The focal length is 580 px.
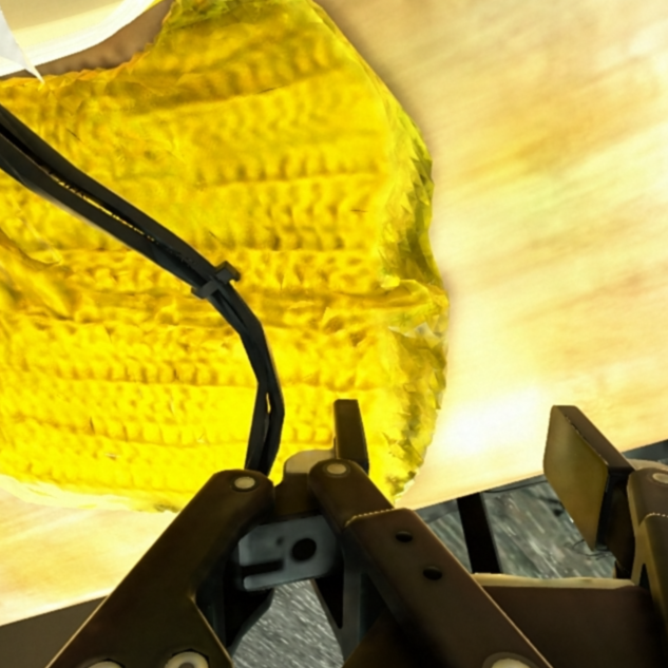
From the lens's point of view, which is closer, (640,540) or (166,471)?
(640,540)

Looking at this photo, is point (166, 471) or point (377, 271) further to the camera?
point (166, 471)

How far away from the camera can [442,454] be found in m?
0.244

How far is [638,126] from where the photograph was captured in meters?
0.173

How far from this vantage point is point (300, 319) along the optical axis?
0.658 feet

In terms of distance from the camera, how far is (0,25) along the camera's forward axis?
0.215ft

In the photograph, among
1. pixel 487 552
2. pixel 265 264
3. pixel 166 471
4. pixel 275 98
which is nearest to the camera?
pixel 275 98

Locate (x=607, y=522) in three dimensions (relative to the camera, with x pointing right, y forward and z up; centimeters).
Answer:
(6.0, 13.1, -4.2)

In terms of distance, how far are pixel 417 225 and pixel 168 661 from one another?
144 millimetres

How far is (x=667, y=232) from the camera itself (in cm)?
19.1

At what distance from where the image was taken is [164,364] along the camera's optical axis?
21.0cm

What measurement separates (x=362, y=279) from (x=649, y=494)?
106 mm

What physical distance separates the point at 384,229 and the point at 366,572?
11.6 cm

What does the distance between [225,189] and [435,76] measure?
70 millimetres

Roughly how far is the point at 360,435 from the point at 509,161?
0.323 ft

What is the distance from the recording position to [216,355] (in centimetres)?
20.7

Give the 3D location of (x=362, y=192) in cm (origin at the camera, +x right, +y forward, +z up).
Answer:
(0.9, 17.8, 4.4)

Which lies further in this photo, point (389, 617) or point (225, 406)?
point (225, 406)

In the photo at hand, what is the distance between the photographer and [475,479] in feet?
0.824

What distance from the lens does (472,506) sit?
46.06 inches

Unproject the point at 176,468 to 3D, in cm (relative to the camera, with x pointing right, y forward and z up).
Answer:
(-6.5, 23.8, -5.6)

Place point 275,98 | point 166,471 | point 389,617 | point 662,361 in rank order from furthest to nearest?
point 166,471, point 662,361, point 275,98, point 389,617

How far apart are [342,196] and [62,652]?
13.9 centimetres
